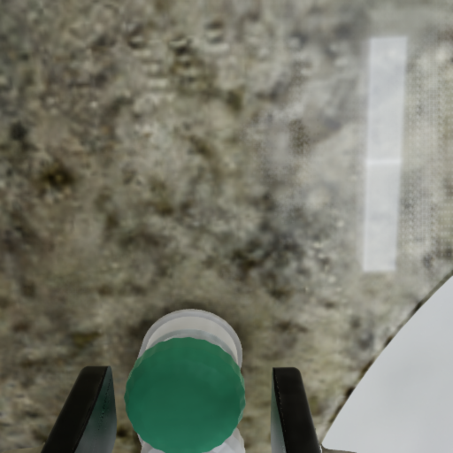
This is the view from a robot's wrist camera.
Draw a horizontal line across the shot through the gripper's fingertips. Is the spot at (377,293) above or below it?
The spot at (377,293) appears above the gripper's fingertips in the shot.
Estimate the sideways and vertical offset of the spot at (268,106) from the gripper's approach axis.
Go 2.0 centimeters right and 7.1 centimeters up.
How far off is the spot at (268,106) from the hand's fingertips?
Around 7.8 centimeters, I'd say.
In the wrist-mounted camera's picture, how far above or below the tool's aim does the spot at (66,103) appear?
Moving 7.2 centimeters up aligns it.
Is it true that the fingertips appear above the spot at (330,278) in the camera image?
No.
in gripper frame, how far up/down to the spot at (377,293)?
Move 1.7 centimeters up.
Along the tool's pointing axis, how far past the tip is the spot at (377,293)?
About 2.4 centimeters along the axis.
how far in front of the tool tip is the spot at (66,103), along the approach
2.4 centimeters more.
